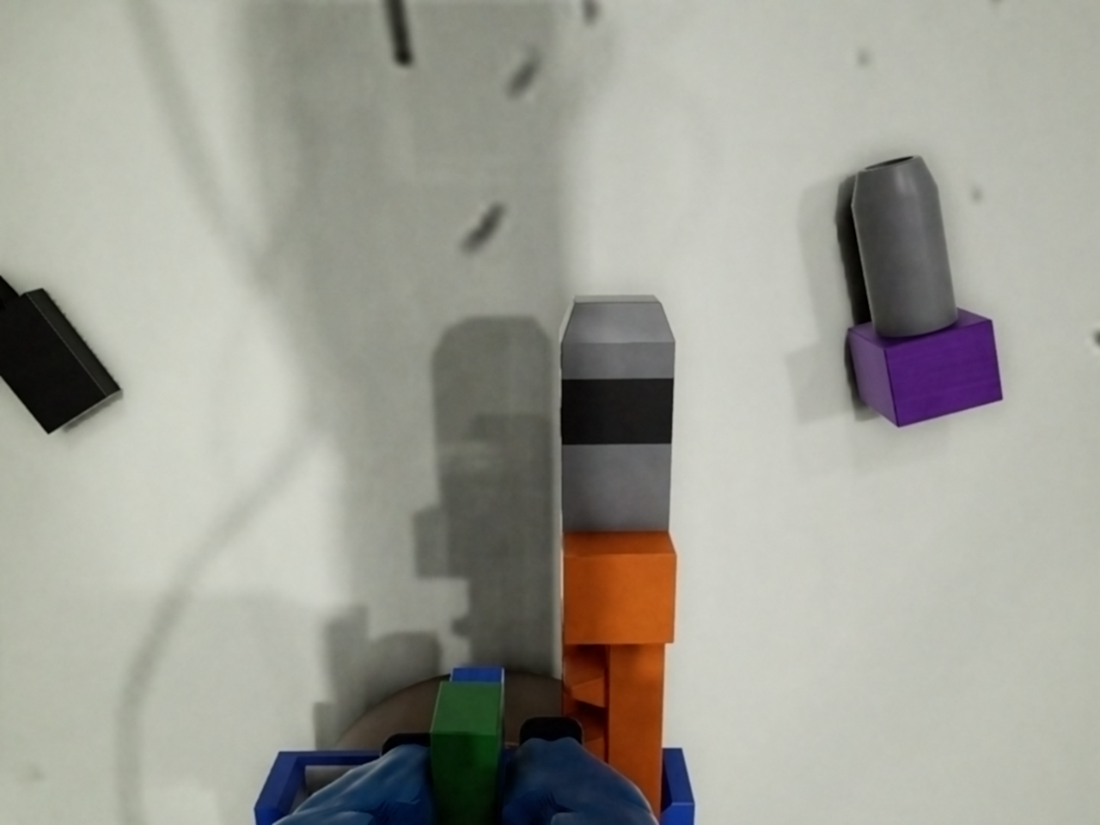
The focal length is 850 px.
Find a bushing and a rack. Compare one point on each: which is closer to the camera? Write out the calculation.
Bushing: at (901, 360), depth ≈ 15.6 cm
Rack: at (634, 412), depth ≈ 13.6 cm
Comparison: 13.6 < 15.6
Closer to the camera: rack
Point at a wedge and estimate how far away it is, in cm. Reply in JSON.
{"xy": [57, 371], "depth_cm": 17.0}
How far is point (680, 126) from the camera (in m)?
0.163
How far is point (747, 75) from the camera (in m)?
0.161
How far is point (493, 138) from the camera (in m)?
0.164
